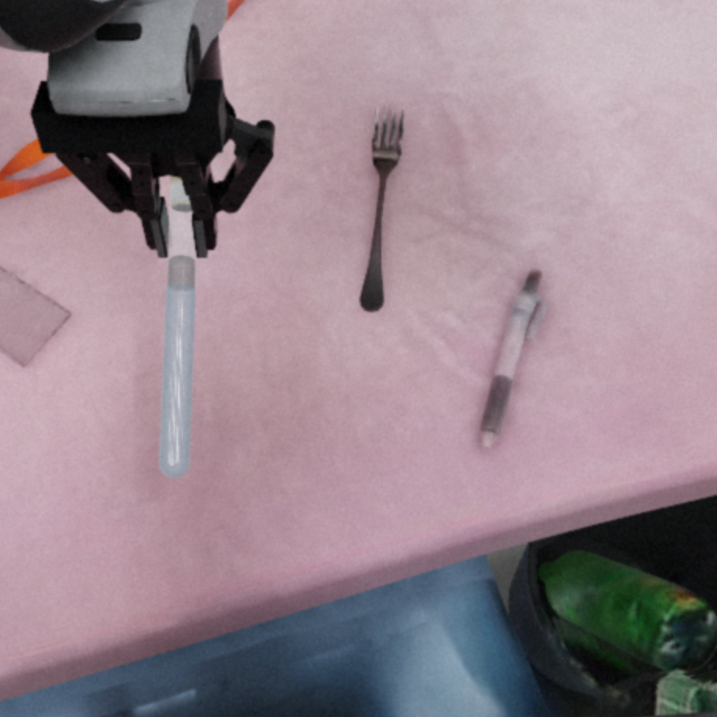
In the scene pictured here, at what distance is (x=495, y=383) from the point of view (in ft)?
2.198

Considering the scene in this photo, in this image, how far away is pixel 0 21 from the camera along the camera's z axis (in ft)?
1.046

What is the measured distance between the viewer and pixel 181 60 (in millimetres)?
405

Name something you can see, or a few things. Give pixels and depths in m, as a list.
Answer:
- tube (174,358): 0.577 m
- fork (370,286): 0.708 m

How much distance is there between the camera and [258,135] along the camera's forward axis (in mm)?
529

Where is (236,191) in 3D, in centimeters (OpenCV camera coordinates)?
(-7.5, -10.2, 55.2)

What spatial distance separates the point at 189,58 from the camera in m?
0.417

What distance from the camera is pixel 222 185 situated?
567mm

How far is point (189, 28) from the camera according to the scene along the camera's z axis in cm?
41.3

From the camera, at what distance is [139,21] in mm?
411
